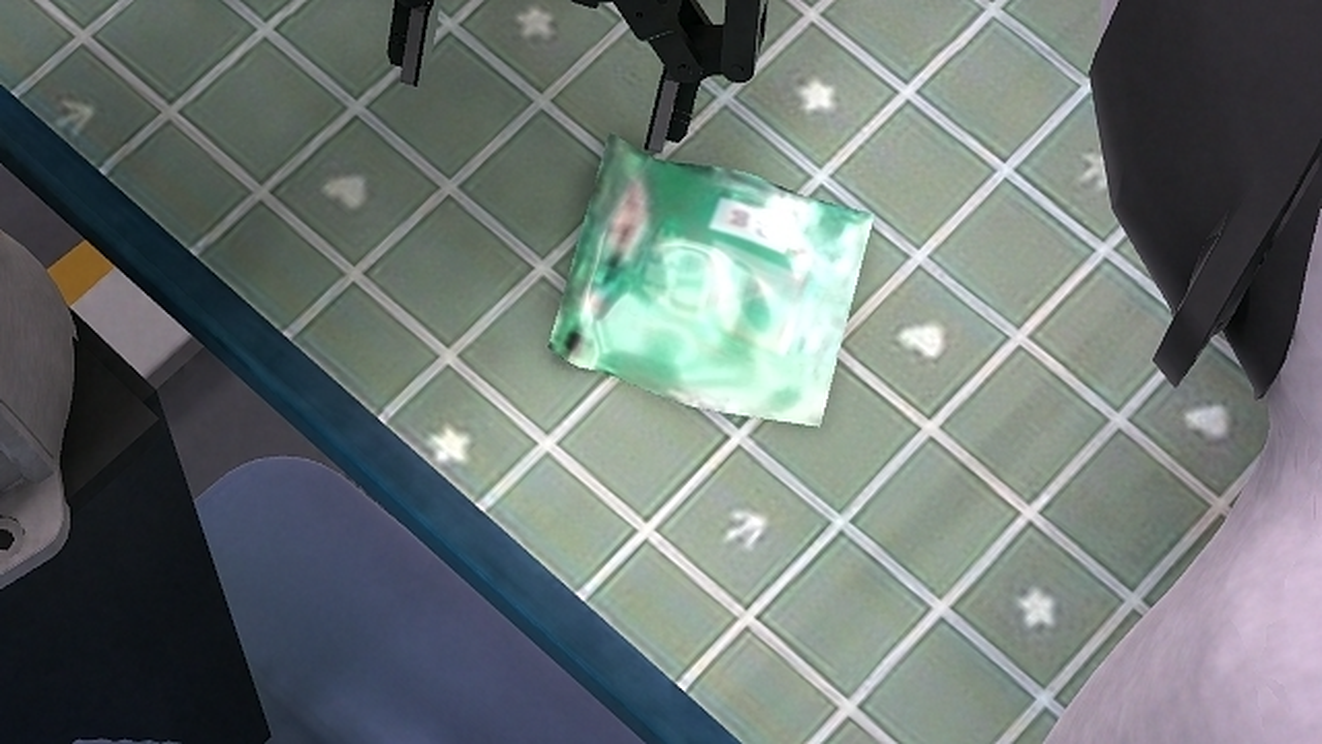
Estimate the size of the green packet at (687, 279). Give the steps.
Physical size ~ 10.4 cm
Endpoints: (576, 248), (846, 325)
Apparent size = sqrt((846 - 576)**2 + (325 - 248)**2) = 281 px
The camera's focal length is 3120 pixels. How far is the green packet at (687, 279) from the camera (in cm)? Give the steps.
Distance = focal length * physical size / apparent size = 3120 * 10.4 / 281 = 115.5 cm
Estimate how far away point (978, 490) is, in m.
1.125
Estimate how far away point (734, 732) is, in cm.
108.7
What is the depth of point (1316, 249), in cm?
44.1
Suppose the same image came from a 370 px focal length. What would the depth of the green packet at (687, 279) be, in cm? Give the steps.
Distance = focal length * physical size / apparent size = 370 * 10.4 / 281 = 13.7 cm
